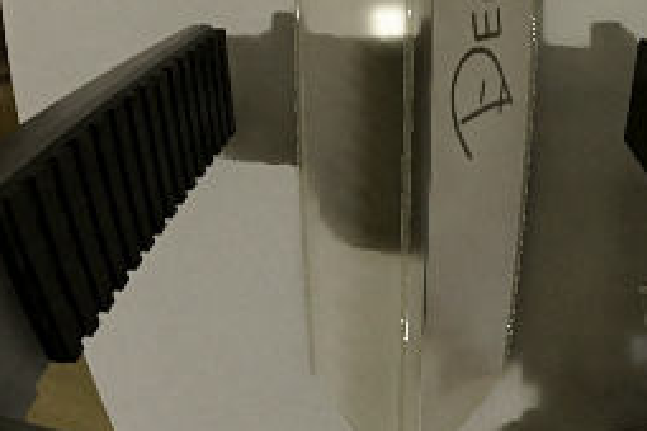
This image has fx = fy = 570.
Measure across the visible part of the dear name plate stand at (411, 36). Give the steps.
Physical size ≈ 6.2 cm
Edge pixels: (294, 33), (537, 40)
Size in the image = √((537 - 294)² + (40 - 33)²) = 243 px
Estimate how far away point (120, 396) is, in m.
0.19
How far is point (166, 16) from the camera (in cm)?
14.3
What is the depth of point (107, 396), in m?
0.19
